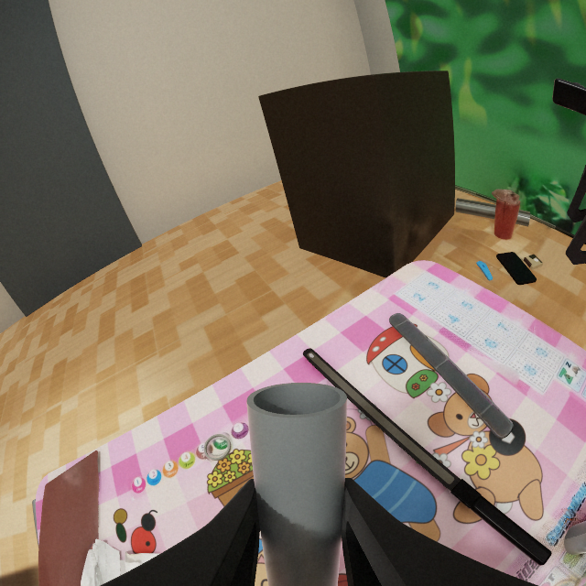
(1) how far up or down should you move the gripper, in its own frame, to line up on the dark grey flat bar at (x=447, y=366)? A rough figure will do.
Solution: Down by 3 cm
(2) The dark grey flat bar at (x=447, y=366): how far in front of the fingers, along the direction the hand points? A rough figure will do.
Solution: About 17 cm
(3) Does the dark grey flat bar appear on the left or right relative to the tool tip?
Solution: Right
